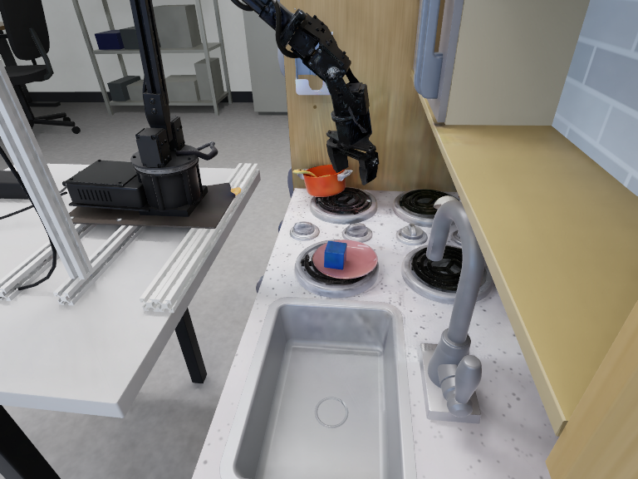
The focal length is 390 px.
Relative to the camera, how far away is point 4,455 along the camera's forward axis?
512 mm

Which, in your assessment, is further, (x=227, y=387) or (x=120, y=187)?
(x=120, y=187)

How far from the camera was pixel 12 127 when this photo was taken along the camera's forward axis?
38.3cm

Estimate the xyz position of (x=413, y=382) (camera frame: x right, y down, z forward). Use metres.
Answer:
(0.107, 0.162, 0.444)

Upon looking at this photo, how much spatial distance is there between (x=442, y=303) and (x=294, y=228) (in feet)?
0.94

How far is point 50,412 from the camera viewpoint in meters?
1.09

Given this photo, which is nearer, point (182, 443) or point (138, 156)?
point (138, 156)

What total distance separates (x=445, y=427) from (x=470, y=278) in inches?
6.52

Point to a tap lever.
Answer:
[470, 366]

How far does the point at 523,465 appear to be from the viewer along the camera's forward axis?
1.202ft

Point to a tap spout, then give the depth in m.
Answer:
(458, 210), 0.359 m

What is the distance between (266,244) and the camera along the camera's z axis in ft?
5.75

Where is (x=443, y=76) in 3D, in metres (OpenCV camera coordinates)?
(0.134, -0.177, 0.423)

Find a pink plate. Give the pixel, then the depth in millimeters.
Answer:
(363, 254), 611 millimeters

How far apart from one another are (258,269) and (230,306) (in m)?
0.23

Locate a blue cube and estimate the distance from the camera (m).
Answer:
(336, 258), 0.571 m

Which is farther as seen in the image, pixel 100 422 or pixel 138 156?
pixel 100 422

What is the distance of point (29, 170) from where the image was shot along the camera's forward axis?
1.340 feet

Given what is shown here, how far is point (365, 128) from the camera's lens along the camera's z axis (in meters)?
0.58

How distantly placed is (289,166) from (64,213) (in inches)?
81.55

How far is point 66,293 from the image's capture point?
469 millimetres
